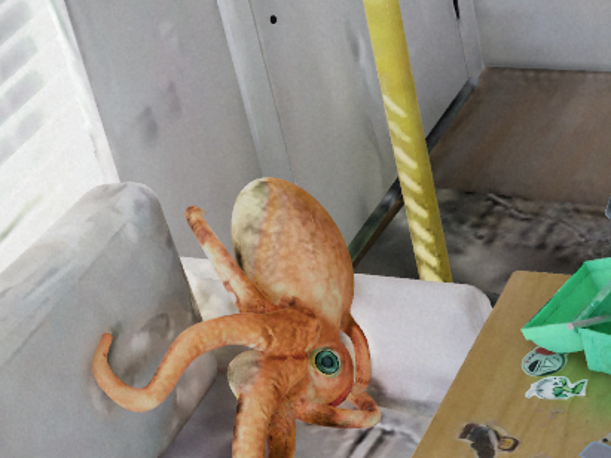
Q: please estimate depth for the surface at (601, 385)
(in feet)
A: Roughly 5.9 feet
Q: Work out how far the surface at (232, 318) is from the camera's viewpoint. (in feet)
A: Roughly 8.2 feet
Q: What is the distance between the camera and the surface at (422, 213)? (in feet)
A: Roughly 10.5 feet
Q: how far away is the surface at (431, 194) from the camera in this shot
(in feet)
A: Roughly 10.5 feet
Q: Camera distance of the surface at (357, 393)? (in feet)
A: Roughly 8.8 feet
